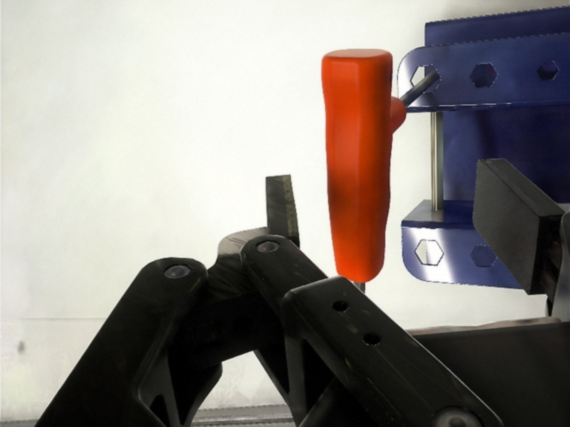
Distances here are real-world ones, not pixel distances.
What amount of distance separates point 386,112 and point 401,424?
10.7 cm

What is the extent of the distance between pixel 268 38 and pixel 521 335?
0.270m

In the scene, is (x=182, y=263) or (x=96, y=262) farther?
(x=96, y=262)

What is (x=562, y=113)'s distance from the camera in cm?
26.6

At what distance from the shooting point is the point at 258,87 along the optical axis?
335 mm

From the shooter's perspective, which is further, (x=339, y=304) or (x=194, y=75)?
(x=194, y=75)

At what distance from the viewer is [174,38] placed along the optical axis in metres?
0.354

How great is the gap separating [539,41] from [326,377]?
15.6cm

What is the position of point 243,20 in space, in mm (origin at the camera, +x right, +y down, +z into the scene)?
(-24, -115, 330)

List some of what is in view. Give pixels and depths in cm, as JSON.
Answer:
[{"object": "orange hex key", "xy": [364, 135], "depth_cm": 15.7}]

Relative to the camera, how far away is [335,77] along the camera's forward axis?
0.497 feet

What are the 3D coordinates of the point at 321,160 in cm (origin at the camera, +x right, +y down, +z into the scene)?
(2.2, -3.1, 32.8)

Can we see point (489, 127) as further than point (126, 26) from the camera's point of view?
No

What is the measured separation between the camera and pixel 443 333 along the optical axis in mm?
91

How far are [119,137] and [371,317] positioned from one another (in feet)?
1.114

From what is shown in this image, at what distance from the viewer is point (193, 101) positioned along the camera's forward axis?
0.358 metres

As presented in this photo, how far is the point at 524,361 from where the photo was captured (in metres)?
0.084

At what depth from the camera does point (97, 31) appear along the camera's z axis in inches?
14.93
